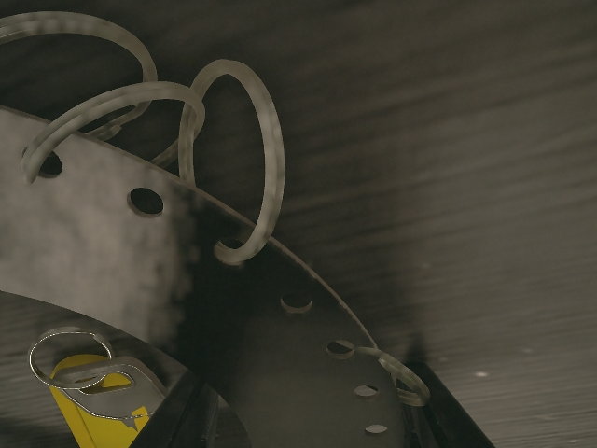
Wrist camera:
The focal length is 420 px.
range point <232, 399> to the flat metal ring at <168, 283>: 27 millimeters.
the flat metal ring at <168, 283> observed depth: 55 millimeters.
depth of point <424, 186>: 68 millimeters.
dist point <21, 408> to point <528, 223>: 129 millimeters.
